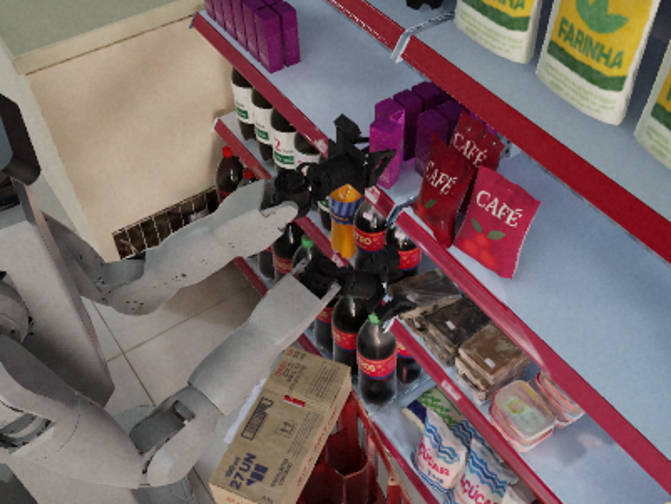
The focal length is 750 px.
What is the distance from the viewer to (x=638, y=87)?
1041 millimetres

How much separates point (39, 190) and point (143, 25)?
1.186 m

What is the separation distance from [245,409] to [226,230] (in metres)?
0.581

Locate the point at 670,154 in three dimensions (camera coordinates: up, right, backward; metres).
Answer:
(0.117, 0.404, -0.902)

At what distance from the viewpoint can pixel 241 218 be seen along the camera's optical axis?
1.298 metres

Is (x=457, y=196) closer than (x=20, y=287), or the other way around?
(x=20, y=287)

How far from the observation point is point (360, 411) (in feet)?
5.920

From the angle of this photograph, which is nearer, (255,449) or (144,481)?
(144,481)

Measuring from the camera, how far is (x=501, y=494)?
5.415ft

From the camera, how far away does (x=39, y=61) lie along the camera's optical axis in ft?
5.961

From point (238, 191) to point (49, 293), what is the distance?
1.309 feet

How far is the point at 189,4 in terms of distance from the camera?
6.397 feet

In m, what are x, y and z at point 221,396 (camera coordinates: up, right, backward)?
(-0.254, -0.201, -1.326)

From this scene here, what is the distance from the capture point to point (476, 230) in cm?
128.0

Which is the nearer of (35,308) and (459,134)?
(35,308)

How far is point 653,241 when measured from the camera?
2.891ft

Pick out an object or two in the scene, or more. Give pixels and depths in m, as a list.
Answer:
- coffee bag (499, 200): 1.234 m
- wrapped block (445, 332): 1.512 m
- purple drink pack (382, 141): 1.368 m
- flat tub (526, 421): 1.414 m
- cola bottle (384, 377): 1.838 m

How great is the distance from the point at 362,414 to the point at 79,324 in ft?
2.752
